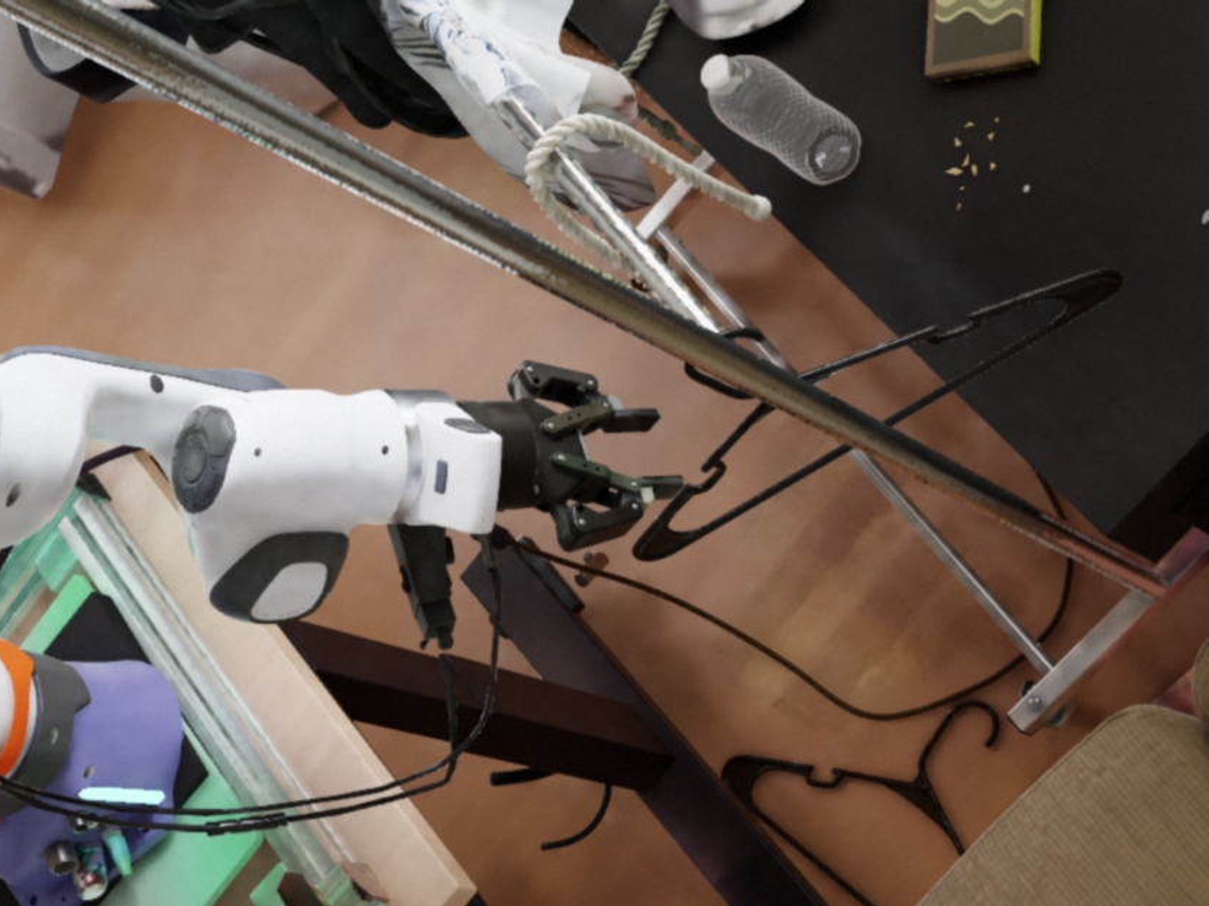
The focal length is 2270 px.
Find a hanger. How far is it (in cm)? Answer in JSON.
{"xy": [739, 772], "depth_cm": 237.3}
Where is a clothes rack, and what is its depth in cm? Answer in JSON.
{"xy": [684, 340], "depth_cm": 138.5}
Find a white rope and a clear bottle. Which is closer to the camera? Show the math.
White rope: pixel (687, 171), depth ≈ 165.4 cm
Clear bottle: pixel (772, 126), depth ≈ 182.5 cm
Comparison: 165.4 < 182.5
Closer to the camera: white rope
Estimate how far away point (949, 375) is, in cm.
182.3
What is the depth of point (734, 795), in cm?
226.8
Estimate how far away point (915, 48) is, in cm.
191.4
